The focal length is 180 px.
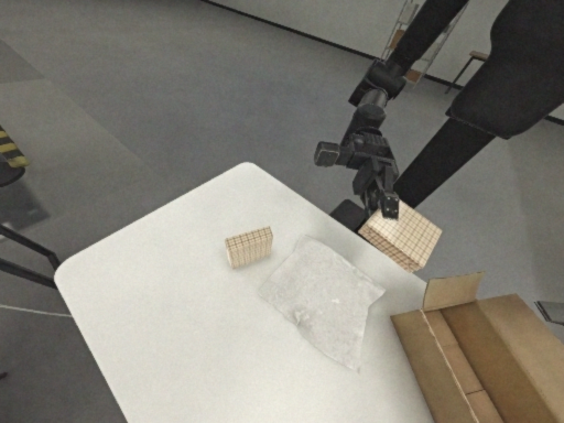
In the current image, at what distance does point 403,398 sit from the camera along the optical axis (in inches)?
13.72

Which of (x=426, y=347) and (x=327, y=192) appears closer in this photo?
(x=426, y=347)

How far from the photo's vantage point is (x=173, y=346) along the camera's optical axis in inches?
13.83

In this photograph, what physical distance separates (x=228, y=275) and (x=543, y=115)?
32.05 inches

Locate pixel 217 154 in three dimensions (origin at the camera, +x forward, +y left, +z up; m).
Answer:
(1.956, 0.689, 0.607)

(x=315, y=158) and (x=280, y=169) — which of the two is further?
(x=280, y=169)

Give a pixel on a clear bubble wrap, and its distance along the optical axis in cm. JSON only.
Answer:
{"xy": [329, 318], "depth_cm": 40.7}

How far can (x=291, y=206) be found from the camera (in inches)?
23.70

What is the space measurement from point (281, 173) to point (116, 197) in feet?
4.659

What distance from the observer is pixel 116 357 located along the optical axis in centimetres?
33.2

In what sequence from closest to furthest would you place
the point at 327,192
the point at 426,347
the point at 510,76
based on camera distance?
the point at 426,347, the point at 510,76, the point at 327,192

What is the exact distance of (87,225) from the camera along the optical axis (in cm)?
127.5

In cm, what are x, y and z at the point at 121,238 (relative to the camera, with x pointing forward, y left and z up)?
(46.6, 40.8, -6.9)

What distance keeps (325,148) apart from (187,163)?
1783mm

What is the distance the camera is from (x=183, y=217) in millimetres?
525

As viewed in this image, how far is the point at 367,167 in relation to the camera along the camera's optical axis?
368 mm

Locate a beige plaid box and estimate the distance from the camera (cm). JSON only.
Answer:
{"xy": [257, 246], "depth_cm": 40.9}

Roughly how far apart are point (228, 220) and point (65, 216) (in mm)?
1564

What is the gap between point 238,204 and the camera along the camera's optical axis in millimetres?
580
